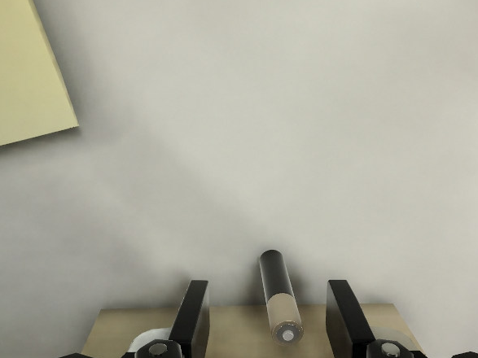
Tell me whether the spot at pixel column 98, row 147 sits left of the fingers. (Y/N)
Y

Tell me whether the spot at pixel column 343, row 166 sits left of the fingers. (Y/N)
N

Tell me whether the spot at pixel column 30, row 352 sits left of the fingers. (Y/N)
Y

In the gripper's camera frame: up or down to point at the spot at pixel column 343, row 166?
up

Along the tool's pointing axis, how far past the tip is the spot at pixel column 30, row 352 (mm)?
20 millimeters

